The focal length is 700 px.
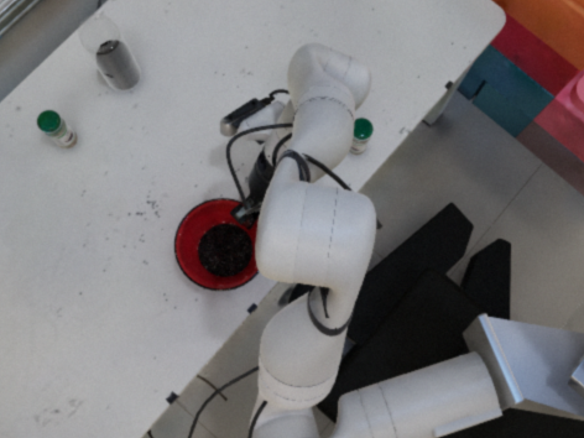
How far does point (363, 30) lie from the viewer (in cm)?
132.7

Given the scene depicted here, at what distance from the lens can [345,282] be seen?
2.039 ft

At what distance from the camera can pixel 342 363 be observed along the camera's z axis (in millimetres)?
1628

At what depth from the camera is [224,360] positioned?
68.38 inches

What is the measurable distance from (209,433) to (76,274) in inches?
25.69

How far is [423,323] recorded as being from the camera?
1.633 metres

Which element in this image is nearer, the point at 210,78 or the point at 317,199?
the point at 317,199

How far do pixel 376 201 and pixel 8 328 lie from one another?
951mm

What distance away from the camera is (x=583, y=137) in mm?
1595

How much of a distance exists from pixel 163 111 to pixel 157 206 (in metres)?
0.177

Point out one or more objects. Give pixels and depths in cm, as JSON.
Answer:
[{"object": "orange building block", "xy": [577, 9], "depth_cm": 127.8}, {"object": "clear jar", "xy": [92, 26], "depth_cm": 117.2}, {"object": "red bowl", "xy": [203, 214], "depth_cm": 120.9}]

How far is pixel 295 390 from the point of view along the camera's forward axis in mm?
764

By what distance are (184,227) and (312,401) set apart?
1.597 ft

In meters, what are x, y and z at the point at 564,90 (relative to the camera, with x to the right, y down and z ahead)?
(0.622, -0.292, 1.557)

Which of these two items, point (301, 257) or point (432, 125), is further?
point (432, 125)

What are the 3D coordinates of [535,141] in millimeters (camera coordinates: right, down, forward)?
(631, -200, 1778)

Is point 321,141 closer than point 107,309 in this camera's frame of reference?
Yes

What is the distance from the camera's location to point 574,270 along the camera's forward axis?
177.6cm
